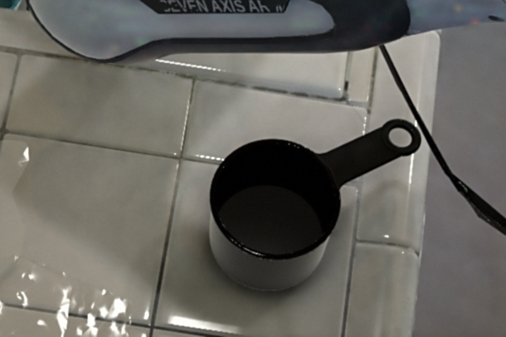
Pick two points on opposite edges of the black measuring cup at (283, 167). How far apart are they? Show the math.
Real size ≈ 6.8 cm
Edge pixels: (253, 141), (339, 215)
Apparent size = √((339 - 253)² + (215 - 141)²) = 113 px
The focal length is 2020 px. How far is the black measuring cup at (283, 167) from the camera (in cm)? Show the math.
Distance from the camera = focal length × real size / apparent size = 2020 × 6.8 / 113 = 121.6 cm
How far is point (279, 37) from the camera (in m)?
1.046
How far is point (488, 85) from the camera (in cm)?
233.6
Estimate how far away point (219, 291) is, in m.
1.210
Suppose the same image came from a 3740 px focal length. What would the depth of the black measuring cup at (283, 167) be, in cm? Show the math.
Distance from the camera = focal length × real size / apparent size = 3740 × 6.8 / 113 = 225.1 cm
